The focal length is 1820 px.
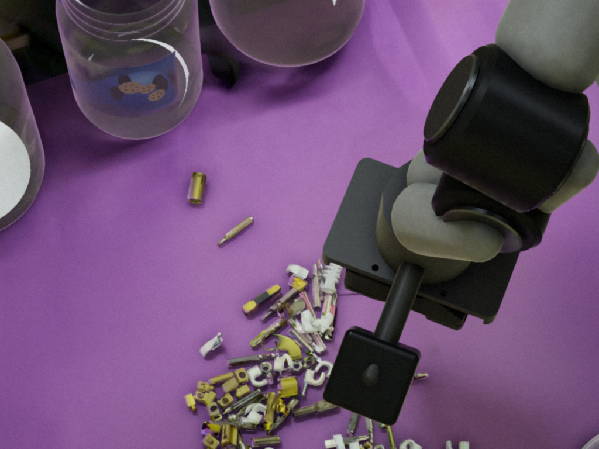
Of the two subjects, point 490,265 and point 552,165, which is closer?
point 552,165

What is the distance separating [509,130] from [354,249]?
0.196 meters

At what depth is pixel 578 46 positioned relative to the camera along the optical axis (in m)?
0.833

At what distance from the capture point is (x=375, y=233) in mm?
1007

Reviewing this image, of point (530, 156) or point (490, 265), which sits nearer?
point (530, 156)

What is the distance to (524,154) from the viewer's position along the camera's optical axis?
2.730 feet

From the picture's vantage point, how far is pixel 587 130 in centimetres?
85.1

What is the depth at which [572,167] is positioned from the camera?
84.5cm

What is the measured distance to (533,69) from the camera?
838 mm

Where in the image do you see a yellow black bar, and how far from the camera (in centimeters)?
(255, 303), 116.5 centimeters

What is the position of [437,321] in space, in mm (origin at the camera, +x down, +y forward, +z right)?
(54, 1021, 77)

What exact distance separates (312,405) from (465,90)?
36.1cm

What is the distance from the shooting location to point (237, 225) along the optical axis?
118.8 centimetres

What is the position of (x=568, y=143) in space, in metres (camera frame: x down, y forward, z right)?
(-0.037, 0.834, 0.123)

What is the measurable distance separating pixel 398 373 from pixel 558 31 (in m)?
0.223

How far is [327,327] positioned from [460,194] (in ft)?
0.921

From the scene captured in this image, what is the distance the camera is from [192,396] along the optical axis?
1.142 meters

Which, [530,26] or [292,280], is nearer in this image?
[530,26]
